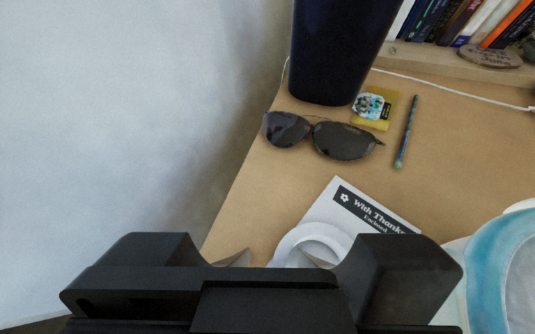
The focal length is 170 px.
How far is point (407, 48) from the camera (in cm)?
31.7
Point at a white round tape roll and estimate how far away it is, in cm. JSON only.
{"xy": [291, 239], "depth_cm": 14.6}
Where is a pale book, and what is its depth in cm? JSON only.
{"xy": [484, 31], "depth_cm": 28.8}
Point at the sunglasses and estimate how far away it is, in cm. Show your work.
Pixel: (283, 134)
Edge pixels: (262, 125), (374, 147)
Apparent span = √((374 − 262)² + (147 − 125)²) = 114 px
Physical span ≈ 14.4 cm
Distance = focal length × physical span / apparent span = 170 × 14.4 / 114 = 21.5 cm
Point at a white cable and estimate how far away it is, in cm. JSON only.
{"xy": [442, 87], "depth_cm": 28.1}
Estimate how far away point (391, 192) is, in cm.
19.5
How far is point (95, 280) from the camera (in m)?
0.04
